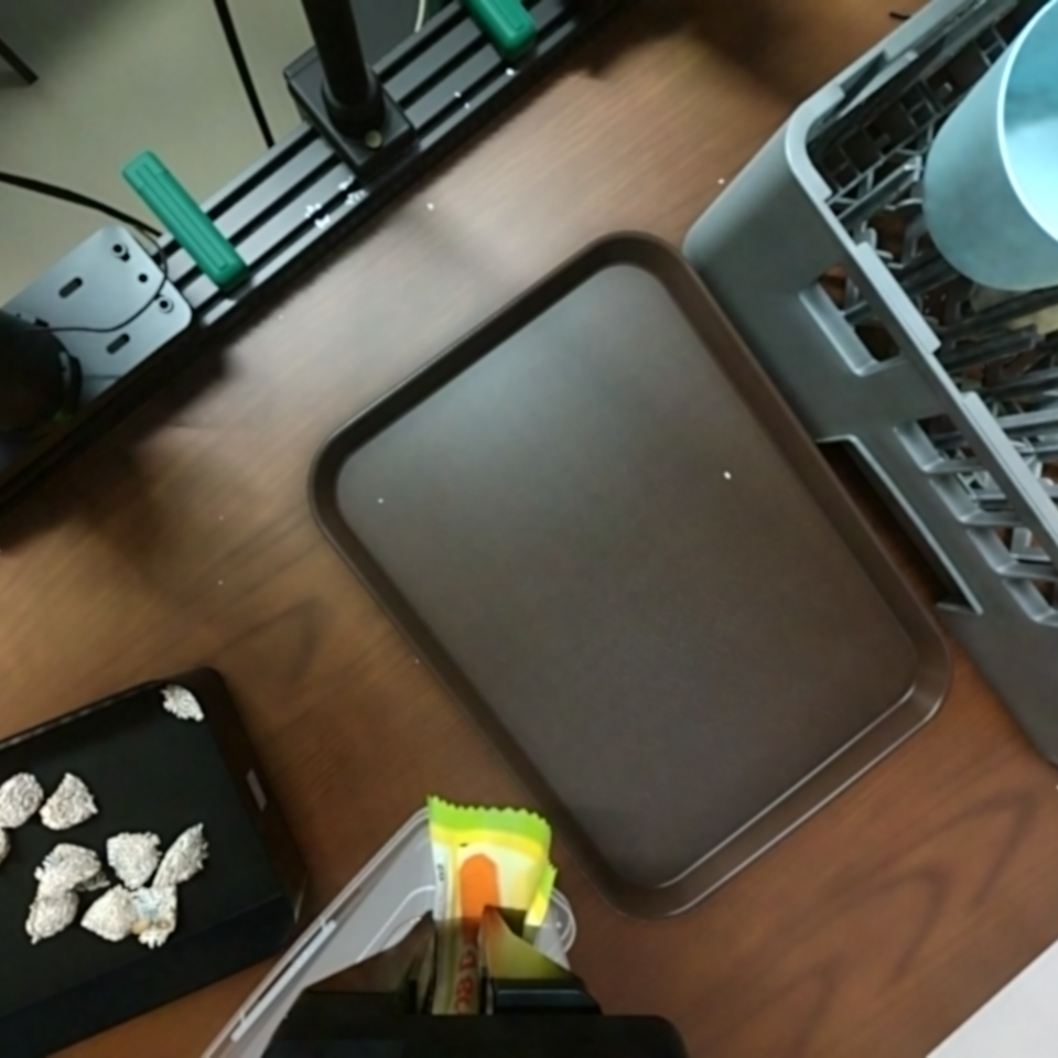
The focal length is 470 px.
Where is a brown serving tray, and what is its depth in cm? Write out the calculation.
Location: (646, 582)
Opposite edges: (459, 337), (817, 814)
Size in the image = sqrt((817 - 459)**2 + (814 - 337)**2) = 596 px
True size ~ 41.7 cm
Distance = focal length * true size / size in the image = 470 * 41.7 / 596 = 32.9 cm
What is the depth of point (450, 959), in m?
0.152
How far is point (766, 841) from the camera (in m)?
0.332
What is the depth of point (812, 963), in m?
0.355
